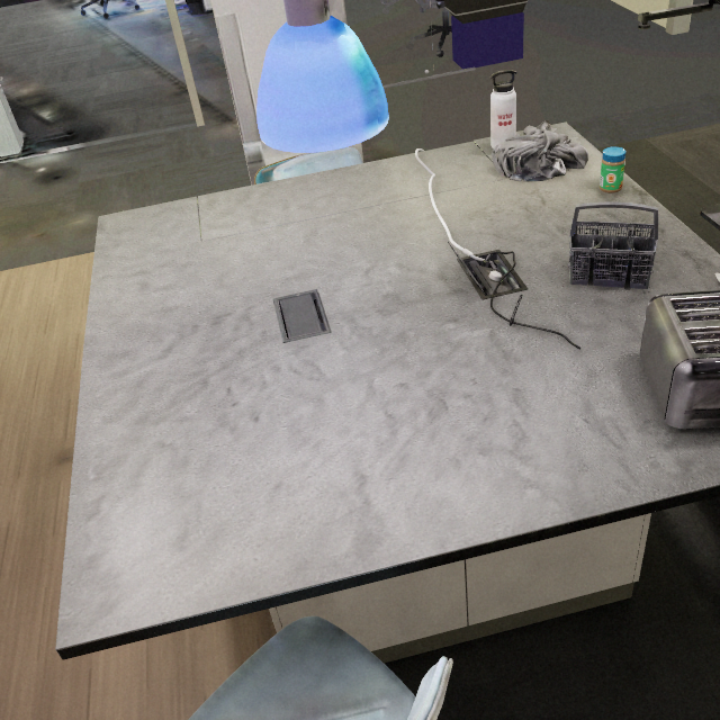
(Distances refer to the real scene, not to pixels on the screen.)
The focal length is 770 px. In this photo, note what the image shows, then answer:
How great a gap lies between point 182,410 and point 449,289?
0.82m

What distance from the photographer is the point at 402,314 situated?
7.005 ft

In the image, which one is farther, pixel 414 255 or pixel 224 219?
pixel 224 219

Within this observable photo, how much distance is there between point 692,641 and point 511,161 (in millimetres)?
1664

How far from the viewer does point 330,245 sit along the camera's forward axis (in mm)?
2471

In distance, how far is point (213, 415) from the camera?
1897mm

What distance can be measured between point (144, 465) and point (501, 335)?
948 mm

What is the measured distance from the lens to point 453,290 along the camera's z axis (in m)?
2.19

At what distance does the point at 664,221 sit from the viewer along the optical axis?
2.35 meters

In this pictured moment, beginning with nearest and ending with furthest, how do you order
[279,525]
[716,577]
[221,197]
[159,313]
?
1. [279,525]
2. [159,313]
3. [716,577]
4. [221,197]

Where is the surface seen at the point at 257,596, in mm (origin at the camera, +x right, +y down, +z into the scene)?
(-197, 453, 1475)

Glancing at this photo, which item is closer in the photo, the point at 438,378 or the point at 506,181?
the point at 438,378

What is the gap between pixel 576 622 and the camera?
240.2 centimetres

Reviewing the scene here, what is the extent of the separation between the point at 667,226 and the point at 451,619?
1.34 meters

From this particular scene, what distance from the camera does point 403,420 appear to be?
71.14 inches

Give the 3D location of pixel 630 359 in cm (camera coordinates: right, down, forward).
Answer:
(66.0, -0.1, 188.1)

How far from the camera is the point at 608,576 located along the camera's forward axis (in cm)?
233.1
